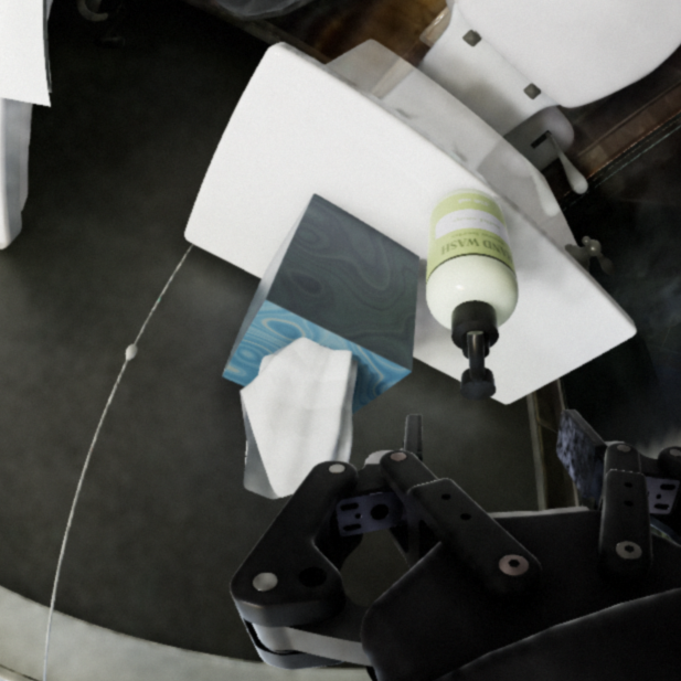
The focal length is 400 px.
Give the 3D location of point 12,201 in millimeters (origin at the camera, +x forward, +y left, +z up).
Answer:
(257, 292, 122)

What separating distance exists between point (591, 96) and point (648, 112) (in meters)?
0.37

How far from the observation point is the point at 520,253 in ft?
1.07

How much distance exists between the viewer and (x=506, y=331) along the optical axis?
0.41 meters

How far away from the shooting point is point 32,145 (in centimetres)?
34.6

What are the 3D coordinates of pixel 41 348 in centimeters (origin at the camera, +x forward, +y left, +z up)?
(27.7, 25.7, -0.1)

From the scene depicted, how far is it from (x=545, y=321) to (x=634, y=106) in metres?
0.76

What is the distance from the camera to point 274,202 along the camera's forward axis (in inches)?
13.25

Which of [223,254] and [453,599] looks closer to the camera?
[453,599]

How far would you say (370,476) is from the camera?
11.9 centimetres

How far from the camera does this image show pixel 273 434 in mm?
245

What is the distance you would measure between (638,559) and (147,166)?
544 mm

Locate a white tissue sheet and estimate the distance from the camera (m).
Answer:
[310,407], 0.255 m

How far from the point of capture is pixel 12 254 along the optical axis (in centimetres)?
29.1

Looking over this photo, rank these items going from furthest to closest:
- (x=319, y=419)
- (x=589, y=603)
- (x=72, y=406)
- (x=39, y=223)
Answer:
(x=39, y=223)
(x=72, y=406)
(x=319, y=419)
(x=589, y=603)

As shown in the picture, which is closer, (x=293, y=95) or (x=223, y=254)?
(x=293, y=95)

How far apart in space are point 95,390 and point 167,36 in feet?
2.34

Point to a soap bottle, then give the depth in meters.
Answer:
(475,302), 0.229 meters

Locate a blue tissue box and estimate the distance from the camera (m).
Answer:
(315,284), 0.269 m

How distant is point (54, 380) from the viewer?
273mm
